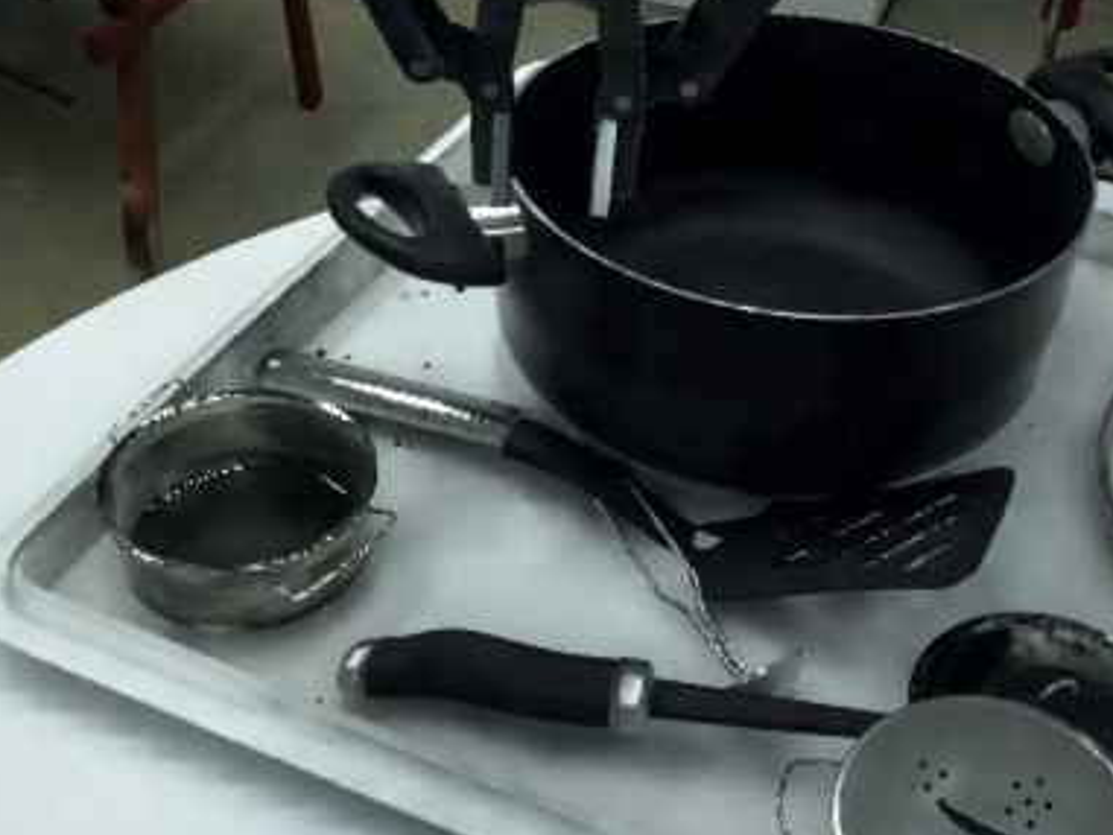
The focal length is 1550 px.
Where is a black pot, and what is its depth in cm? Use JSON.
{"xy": [871, 197], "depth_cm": 77.3}
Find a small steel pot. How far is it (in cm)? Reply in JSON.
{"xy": [182, 503], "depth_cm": 59.6}
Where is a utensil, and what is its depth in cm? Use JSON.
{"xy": [536, 445], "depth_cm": 60.6}
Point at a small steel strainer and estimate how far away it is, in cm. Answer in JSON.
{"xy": [985, 740], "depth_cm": 50.6}
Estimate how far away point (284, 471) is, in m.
0.614
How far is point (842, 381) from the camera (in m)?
0.562
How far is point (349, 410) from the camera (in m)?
0.647
